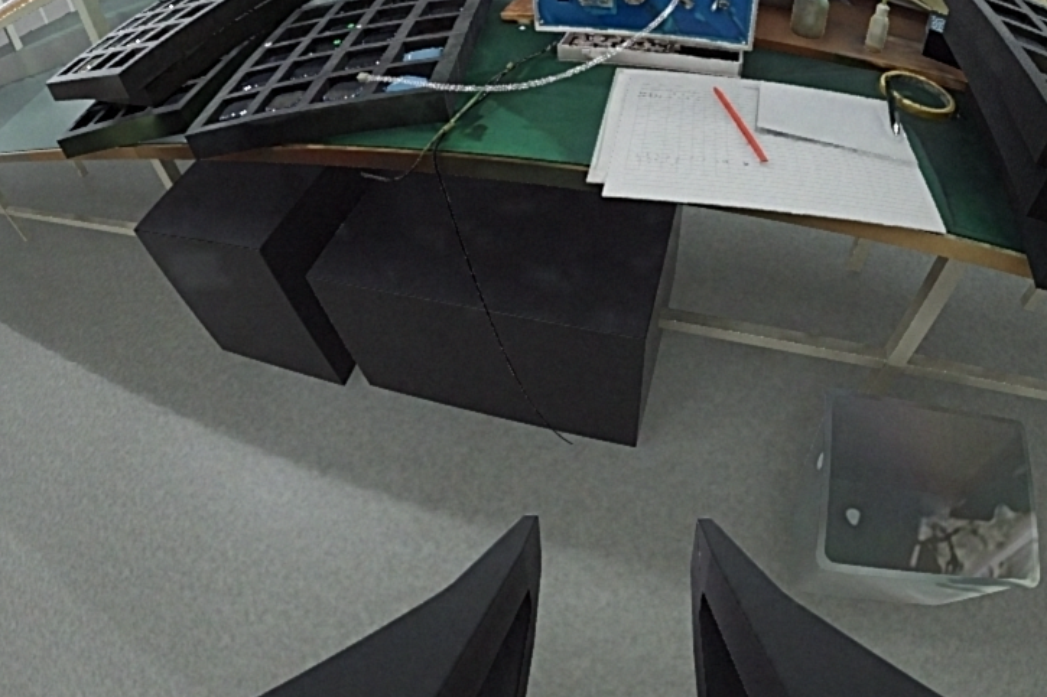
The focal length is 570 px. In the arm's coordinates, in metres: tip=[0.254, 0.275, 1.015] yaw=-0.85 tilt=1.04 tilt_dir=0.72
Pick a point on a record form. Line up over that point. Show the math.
Record form: at (669, 142)
Going straight down, the gripper lands at: (608, 684)
Offset right in the picture ≈ 0.044 m
Offset up in the picture ≈ 0.397 m
Picture right, in the arm's axes = (cos(yaw), sin(yaw)) = (cos(-0.85), sin(-0.85)) = (0.660, -0.751)
Picture up, in the arm's axes = (-sin(yaw), cos(yaw)) = (0.751, 0.660)
Move = offset right × picture right + offset up × picture up = 0.044 × (0.660, -0.751) + 0.397 × (0.751, 0.660) = (0.327, 0.229) m
Target = tip + move = (0.254, 0.275) + (0.327, 0.229) = (0.581, 0.504) m
Distance to move = √(0.327² + 0.229²) = 0.399 m
Lined up already (within 0.02 m)? 0.399 ≥ 0.02, so no
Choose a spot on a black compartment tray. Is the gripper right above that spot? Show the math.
Black compartment tray: at (1034, 84)
Going straight down, the gripper lands at: (608, 684)
Offset right in the picture ≈ 0.300 m
Offset up in the picture ≈ 0.299 m
Picture right, in the arm's axes = (cos(yaw), sin(yaw)) = (cos(-0.85), sin(-0.85)) = (0.660, -0.751)
Picture up, in the arm's axes = (-sin(yaw), cos(yaw)) = (0.751, 0.660)
Move = offset right × picture right + offset up × picture up = 0.300 × (0.660, -0.751) + 0.299 × (0.751, 0.660) = (0.423, -0.028) m
Target = tip + move = (0.254, 0.275) + (0.423, -0.028) = (0.677, 0.247) m
Distance to move = √(0.423² + (-0.028)²) = 0.424 m
Lined up (within 0.02 m)? 0.424 ≥ 0.02, so no
